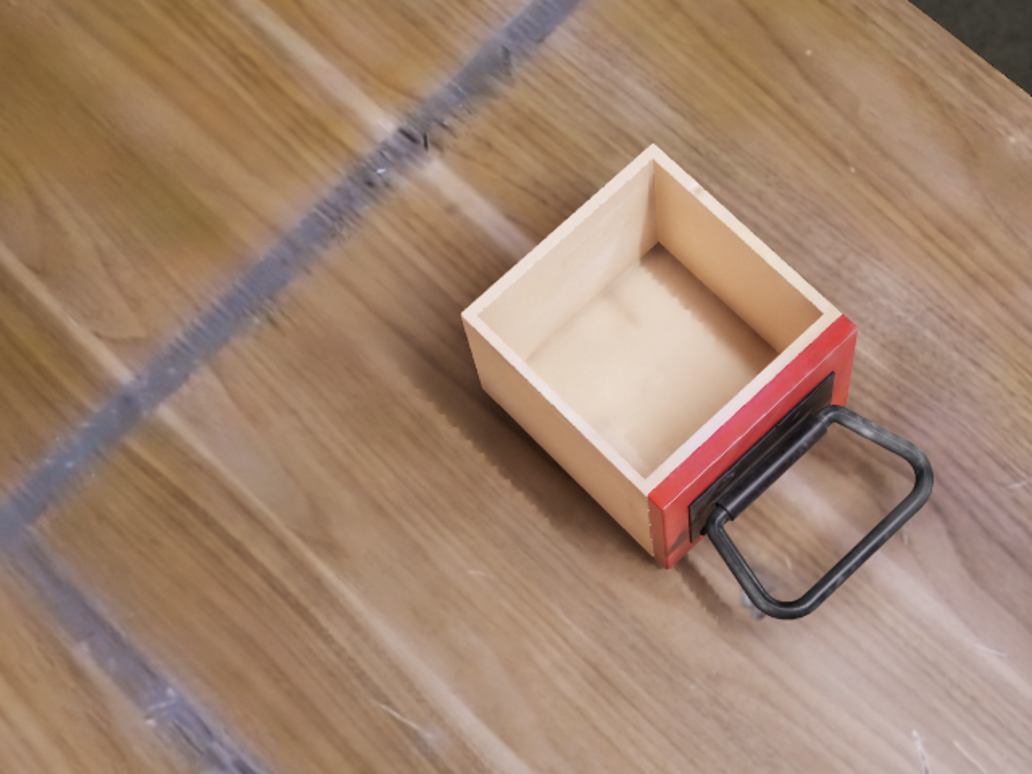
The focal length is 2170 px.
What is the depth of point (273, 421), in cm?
99.6
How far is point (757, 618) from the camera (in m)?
0.944
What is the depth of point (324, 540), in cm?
97.4
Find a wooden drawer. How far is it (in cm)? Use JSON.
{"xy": [587, 342], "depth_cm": 99.4}
